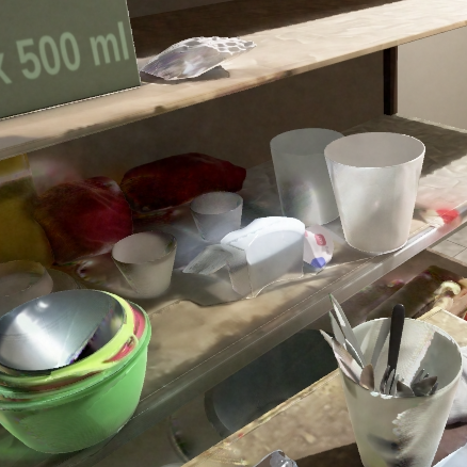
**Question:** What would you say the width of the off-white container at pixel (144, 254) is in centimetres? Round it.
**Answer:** 10 cm

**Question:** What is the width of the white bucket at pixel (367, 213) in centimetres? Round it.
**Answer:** 16 cm

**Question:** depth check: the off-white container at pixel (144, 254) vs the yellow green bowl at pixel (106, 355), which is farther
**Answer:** the off-white container

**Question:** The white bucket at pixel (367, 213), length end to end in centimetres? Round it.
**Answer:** 25 cm

